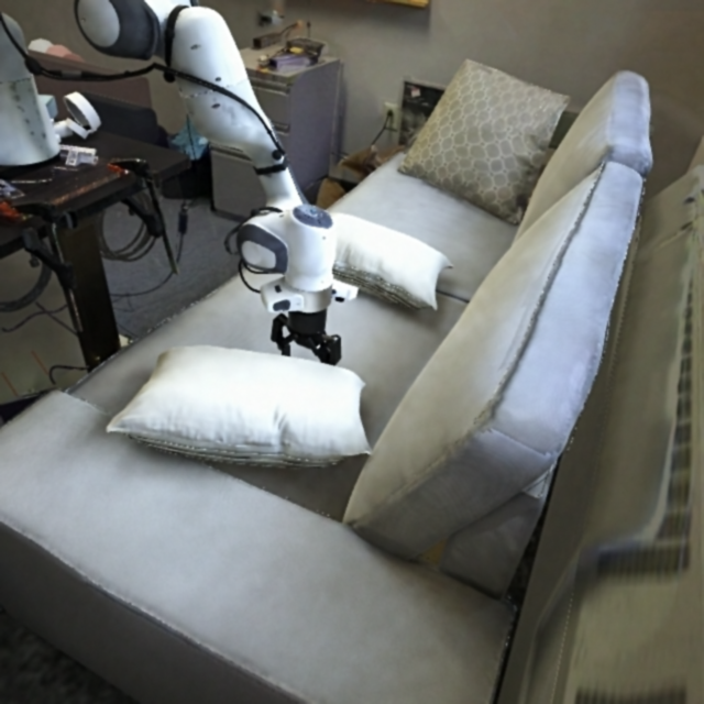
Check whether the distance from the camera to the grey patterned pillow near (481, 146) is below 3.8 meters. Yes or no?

Yes.

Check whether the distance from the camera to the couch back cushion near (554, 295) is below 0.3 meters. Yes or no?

No.

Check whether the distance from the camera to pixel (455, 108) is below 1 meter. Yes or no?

No.

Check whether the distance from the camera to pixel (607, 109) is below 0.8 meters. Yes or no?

No.

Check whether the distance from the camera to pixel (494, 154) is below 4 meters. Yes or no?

Yes.

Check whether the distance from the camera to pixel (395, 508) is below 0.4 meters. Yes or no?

No.

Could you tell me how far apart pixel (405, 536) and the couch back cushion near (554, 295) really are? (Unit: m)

0.399 meters.

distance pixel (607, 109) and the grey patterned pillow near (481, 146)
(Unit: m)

0.460 meters.

